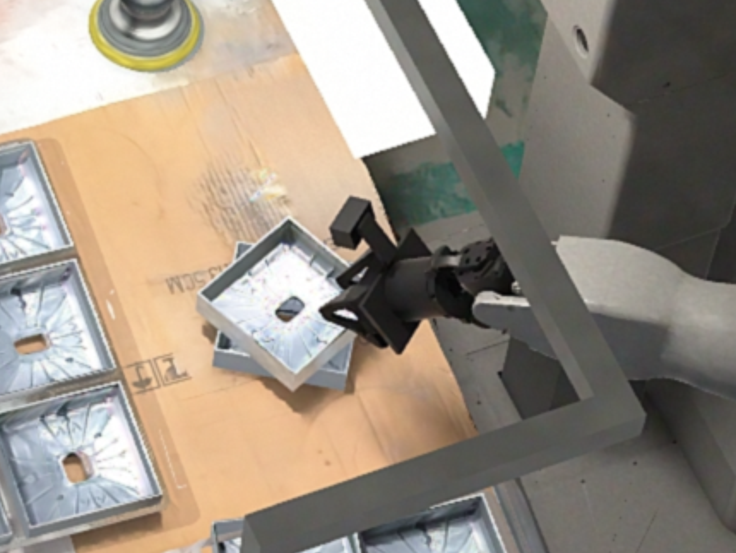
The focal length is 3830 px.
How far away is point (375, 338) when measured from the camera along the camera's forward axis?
3556 millimetres

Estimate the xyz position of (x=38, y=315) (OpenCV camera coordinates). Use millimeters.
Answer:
(-322, 38, 3734)

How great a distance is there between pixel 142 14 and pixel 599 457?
0.773 meters

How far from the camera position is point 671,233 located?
3.882 meters

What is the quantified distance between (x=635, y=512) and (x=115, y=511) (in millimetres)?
825

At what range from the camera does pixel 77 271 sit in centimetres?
373.5

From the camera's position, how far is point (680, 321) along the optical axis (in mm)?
3397

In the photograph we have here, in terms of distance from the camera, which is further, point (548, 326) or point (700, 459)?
point (700, 459)

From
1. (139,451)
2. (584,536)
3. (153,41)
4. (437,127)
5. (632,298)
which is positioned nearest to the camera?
(437,127)

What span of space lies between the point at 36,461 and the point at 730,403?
871 millimetres

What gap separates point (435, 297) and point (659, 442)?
0.864 metres

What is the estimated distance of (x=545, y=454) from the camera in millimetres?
2435

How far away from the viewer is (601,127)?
3.747 m

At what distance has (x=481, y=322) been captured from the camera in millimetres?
3503

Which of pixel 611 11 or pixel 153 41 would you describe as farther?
pixel 153 41

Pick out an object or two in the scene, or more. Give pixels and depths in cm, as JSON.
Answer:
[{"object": "silver metal box", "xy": [262, 285], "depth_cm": 375.2}, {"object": "grey orbital sander", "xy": [153, 12], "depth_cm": 388.7}]

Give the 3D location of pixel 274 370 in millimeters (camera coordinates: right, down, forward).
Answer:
(-90, 91, 3692)

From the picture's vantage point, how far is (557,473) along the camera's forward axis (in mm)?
4253
